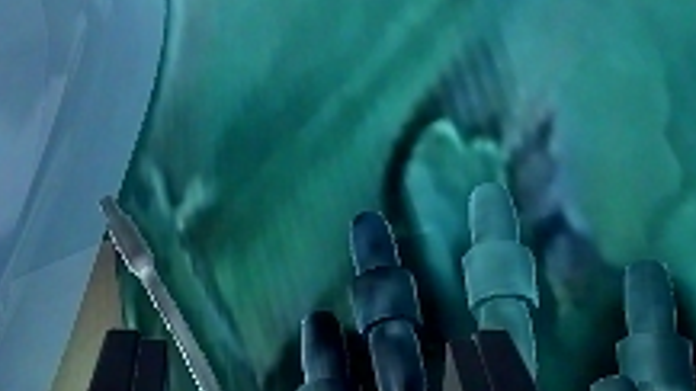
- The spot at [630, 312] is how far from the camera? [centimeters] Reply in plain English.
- Looks like 24.2 cm.
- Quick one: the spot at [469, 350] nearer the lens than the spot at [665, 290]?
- Yes.
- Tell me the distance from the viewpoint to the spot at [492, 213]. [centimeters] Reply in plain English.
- 25.0 cm, roughly.
